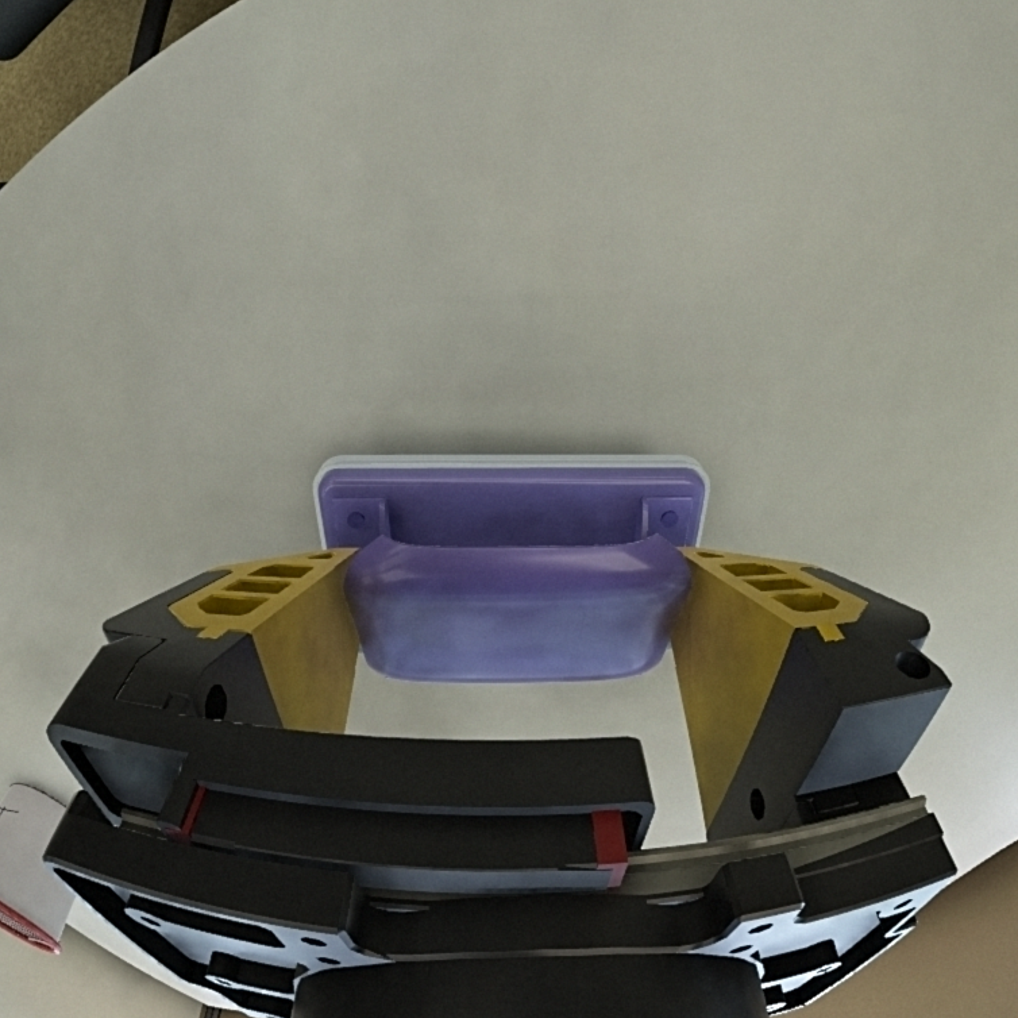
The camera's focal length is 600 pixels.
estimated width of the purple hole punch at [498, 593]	6.9 cm
